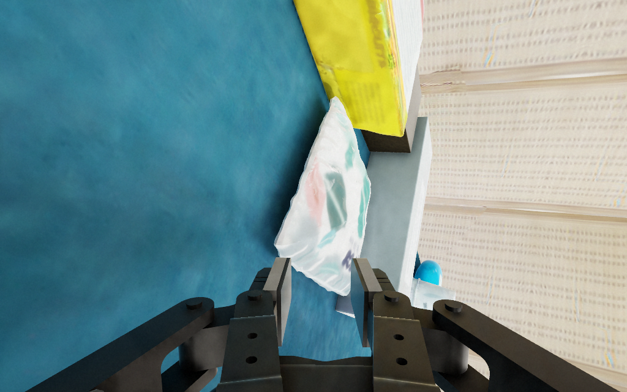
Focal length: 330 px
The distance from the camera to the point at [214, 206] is 0.173 m.
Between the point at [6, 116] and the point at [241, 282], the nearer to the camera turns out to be the point at [6, 116].
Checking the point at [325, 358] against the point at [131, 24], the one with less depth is the point at [131, 24].
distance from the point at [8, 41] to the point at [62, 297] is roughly 0.080 m
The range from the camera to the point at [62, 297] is 0.112 m.
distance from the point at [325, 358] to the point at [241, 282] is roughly 0.190 m
